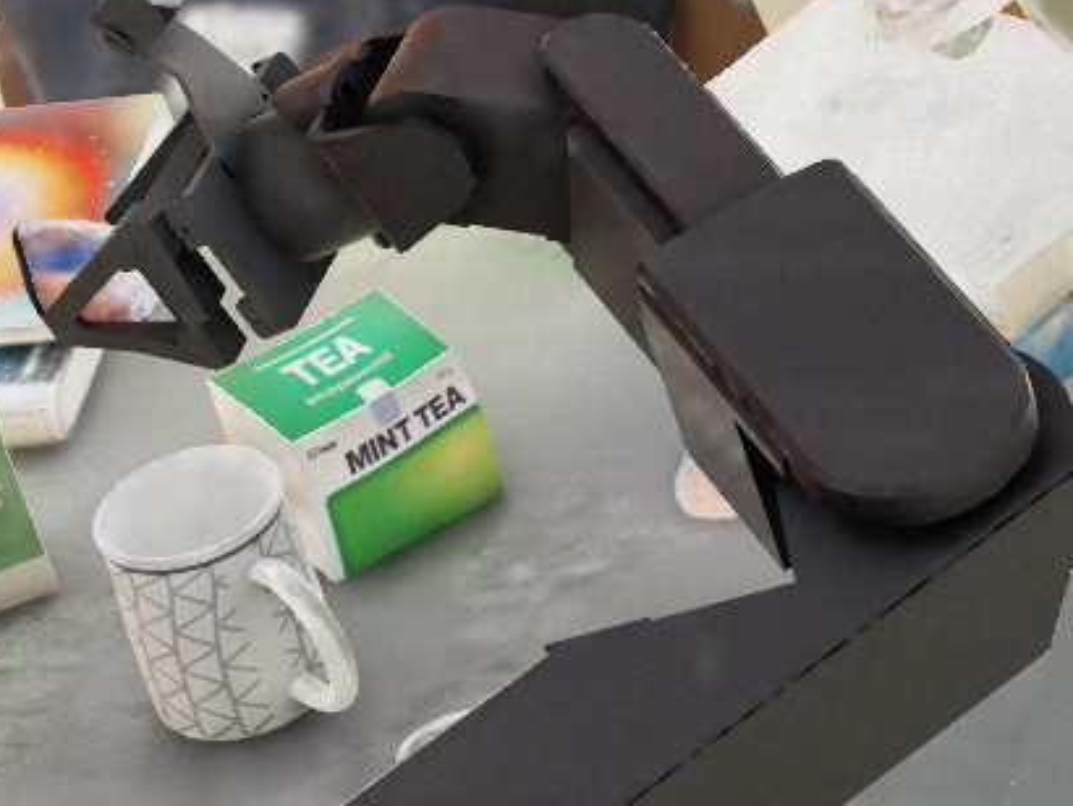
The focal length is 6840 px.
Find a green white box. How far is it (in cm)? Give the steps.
Location: (378, 485)
Opposite edges: (303, 330), (418, 538)
Span in pixels = sqrt((418 - 303)^2 + (538 - 330)^2) = 238 px
Physical span: about 9.9 cm
Distance = focal length * physical span / span in pixels = 6840 * 9.9 / 238 = 284.5 cm
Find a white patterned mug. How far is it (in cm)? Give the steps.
Location: (218, 584)
Opposite edges: (169, 455), (272, 729)
Span in pixels = sqrt((272 - 169)^2 + (729 - 455)^2) = 293 px
Physical span: about 11.8 cm
Distance = focal length * physical span / span in pixels = 6840 * 11.8 / 293 = 275.5 cm
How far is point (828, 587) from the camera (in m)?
2.19
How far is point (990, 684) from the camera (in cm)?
222.3
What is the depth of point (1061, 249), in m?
2.71
